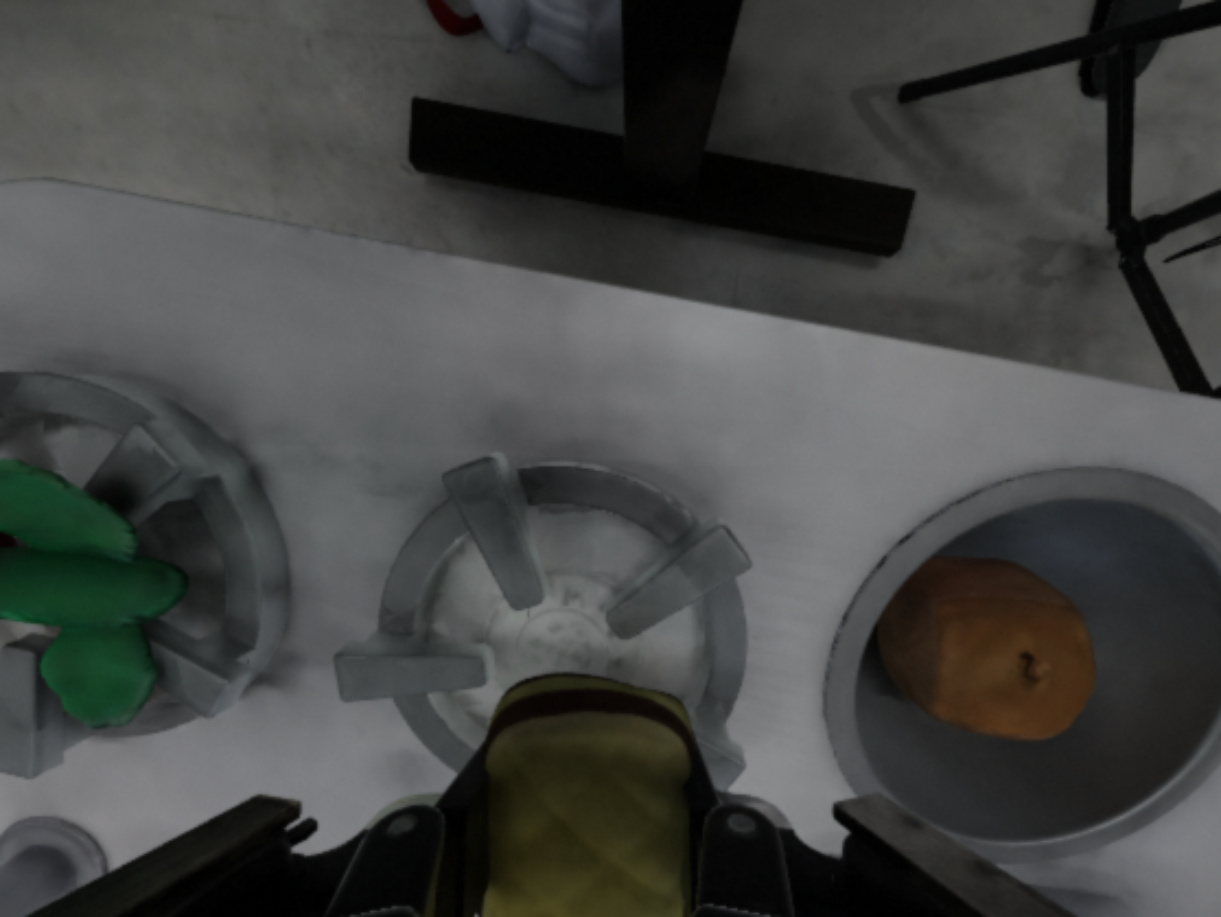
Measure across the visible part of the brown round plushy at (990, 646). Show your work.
Real size: about 7.2 cm
Opposite edges: (938, 721), (1040, 578)
Size in the image = sqrt((1040 - 938)^2 + (721 - 578)^2) = 176 px
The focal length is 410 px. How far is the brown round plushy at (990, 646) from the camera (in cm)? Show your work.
Distance from the camera = focal length * real size / size in the image = 410 * 7.2 / 176 = 16.8 cm
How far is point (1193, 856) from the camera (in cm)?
17.4
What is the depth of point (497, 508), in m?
0.121
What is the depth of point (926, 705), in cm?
17.8
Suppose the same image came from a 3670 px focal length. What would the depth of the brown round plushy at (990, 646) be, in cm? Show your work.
Distance from the camera = focal length * real size / size in the image = 3670 * 7.2 / 176 = 150.1 cm
